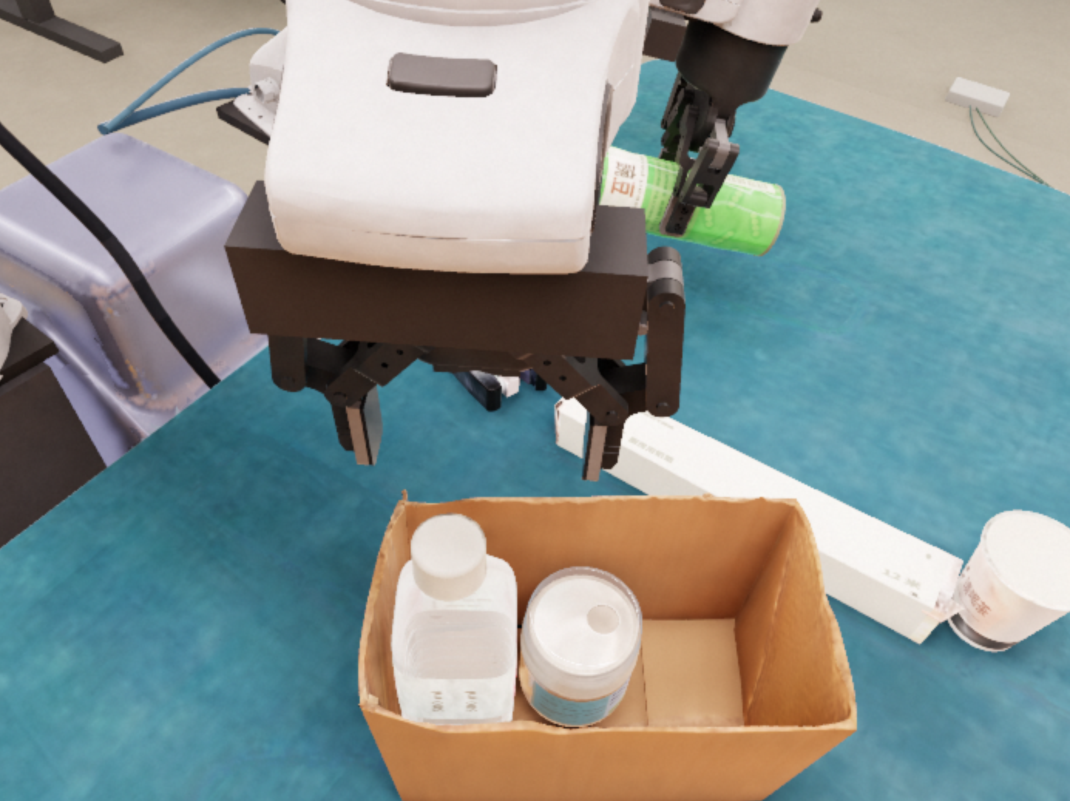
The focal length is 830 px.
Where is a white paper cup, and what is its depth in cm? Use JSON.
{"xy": [1044, 559], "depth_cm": 57.5}
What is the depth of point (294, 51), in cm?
16.8
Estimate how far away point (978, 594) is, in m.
0.558
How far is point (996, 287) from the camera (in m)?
0.852
